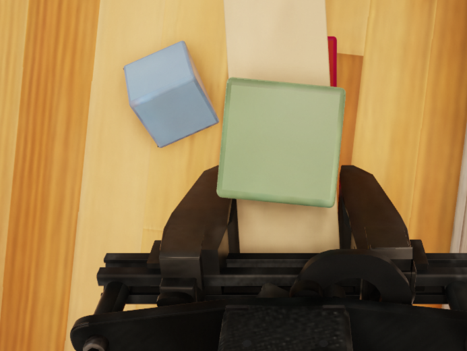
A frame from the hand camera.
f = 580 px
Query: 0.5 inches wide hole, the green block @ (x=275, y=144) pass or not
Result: No.
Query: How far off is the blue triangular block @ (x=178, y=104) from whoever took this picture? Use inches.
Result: Approximately 9.6 inches.
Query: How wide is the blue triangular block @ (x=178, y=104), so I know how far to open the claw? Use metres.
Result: Approximately 0.031 metres.
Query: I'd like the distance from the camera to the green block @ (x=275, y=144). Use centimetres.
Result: Approximately 13.8 centimetres.
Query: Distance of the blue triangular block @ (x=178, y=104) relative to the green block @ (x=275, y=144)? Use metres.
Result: Approximately 0.117 metres.
